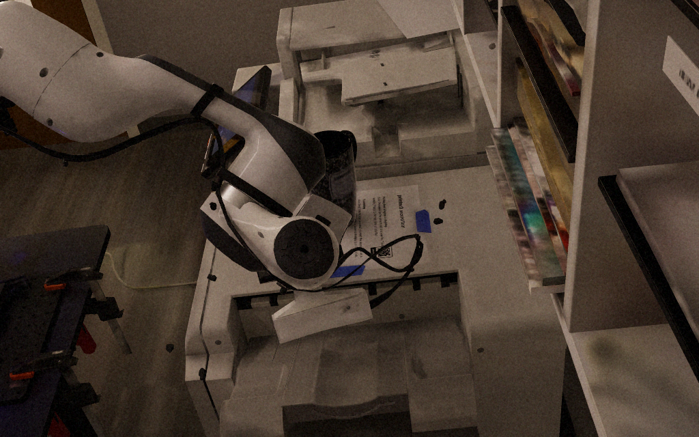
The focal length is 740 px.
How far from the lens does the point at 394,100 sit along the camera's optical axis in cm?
154.7

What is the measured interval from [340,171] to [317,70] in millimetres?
409

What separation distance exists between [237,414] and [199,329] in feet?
0.607

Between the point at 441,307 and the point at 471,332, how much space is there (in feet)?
0.508

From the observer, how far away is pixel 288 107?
1.522m

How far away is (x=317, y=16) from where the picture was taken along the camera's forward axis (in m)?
1.643

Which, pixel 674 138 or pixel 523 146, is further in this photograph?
pixel 523 146

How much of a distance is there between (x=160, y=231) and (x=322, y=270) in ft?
7.567

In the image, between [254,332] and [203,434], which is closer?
[254,332]

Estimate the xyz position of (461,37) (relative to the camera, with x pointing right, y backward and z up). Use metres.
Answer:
(0.229, -1.505, 0.370)

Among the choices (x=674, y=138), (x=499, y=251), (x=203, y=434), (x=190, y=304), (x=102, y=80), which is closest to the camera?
(x=674, y=138)

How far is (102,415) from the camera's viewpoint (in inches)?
90.38

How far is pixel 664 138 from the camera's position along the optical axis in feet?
1.357

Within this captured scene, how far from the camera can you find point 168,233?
3003mm

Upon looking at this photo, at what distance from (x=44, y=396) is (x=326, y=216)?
57.2cm

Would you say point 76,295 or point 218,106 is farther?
point 76,295

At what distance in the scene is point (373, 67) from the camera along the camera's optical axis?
147.3 centimetres

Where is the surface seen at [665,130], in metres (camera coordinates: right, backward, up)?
(0.176, -0.411, 0.049)

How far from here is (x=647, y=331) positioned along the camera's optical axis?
501mm

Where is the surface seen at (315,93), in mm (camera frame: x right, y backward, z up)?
(-76, -1616, 273)

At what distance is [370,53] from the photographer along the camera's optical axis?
5.078ft

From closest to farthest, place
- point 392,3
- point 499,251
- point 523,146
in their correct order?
point 523,146, point 499,251, point 392,3

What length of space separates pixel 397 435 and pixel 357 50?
2.804 ft
